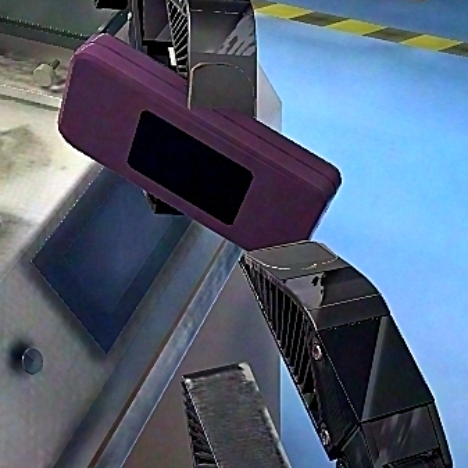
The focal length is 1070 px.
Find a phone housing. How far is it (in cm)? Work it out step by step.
Pixel: (121, 95)
Edges: (66, 75), (319, 225)
Span in the image = √((319 - 66)² + (225 - 75)²) = 294 px
True span ≈ 10.9 cm
Depth = focal length × true span / span in the image = 1070 × 10.9 / 294 = 39.7 cm
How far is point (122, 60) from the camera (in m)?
0.390
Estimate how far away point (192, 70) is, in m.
0.387
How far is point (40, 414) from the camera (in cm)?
72.5
